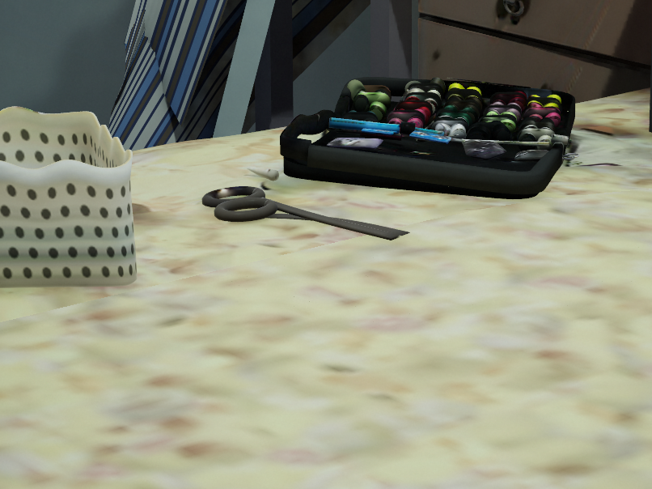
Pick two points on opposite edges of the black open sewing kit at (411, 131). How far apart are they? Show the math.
Real size ≈ 21.3 cm
Opposite edges: (291, 121), (566, 146)
Size in pixels = √((566 - 291)² + (146 - 121)²) = 276 px
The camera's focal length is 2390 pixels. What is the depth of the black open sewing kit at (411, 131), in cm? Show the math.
Depth = focal length · real size / size in pixels = 2390 · 21.3 / 276 = 184.4 cm
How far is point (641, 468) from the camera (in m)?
1.169
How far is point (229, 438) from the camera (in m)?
1.205
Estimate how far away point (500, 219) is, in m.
1.575
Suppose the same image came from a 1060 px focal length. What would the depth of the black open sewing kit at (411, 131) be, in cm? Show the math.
Depth = focal length · real size / size in pixels = 1060 · 21.3 / 276 = 81.8 cm
